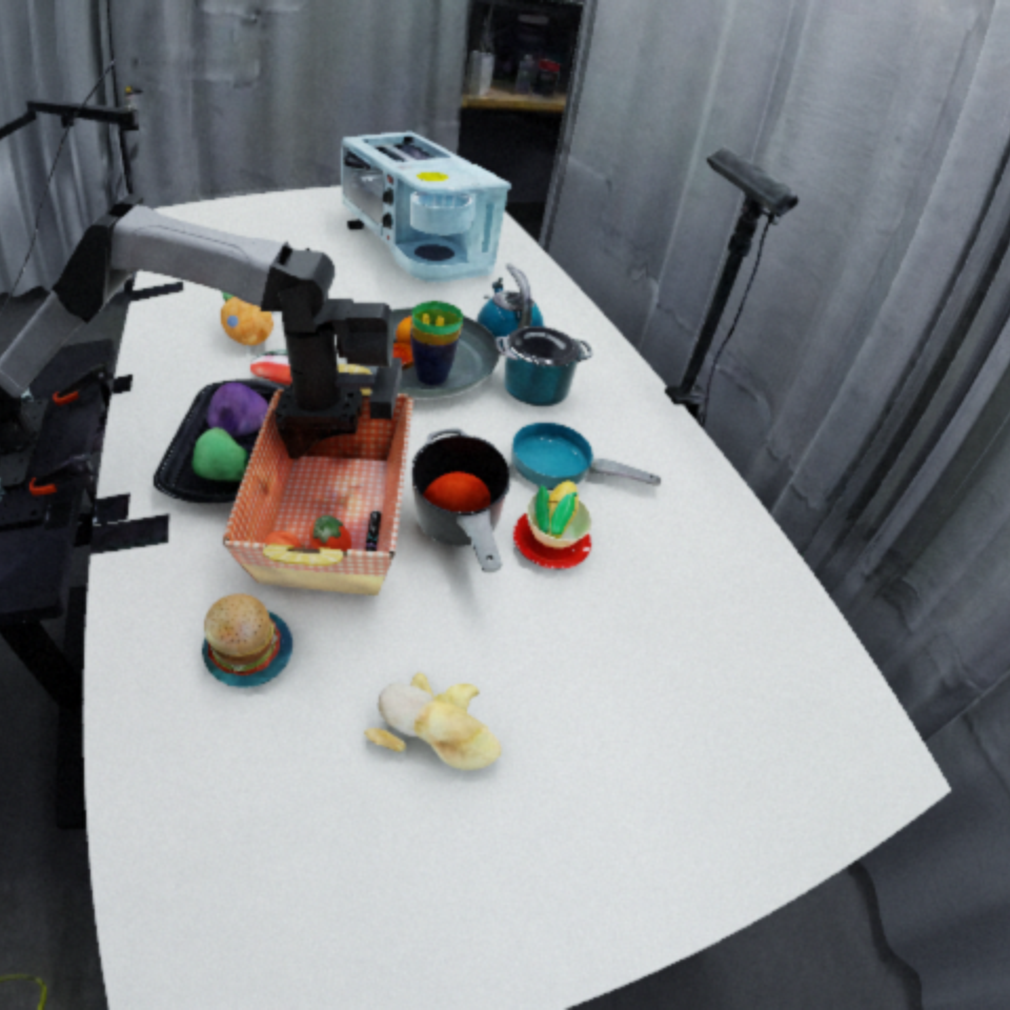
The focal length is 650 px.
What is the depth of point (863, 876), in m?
1.17
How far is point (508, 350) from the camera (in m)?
0.95
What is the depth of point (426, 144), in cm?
134.7
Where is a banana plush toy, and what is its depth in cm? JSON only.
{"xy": [413, 705], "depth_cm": 58.0}
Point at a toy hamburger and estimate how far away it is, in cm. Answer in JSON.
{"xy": [228, 623], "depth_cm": 60.6}
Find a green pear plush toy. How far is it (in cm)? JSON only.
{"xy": [213, 449], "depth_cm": 77.6}
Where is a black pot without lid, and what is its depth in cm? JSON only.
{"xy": [487, 461], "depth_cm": 80.3}
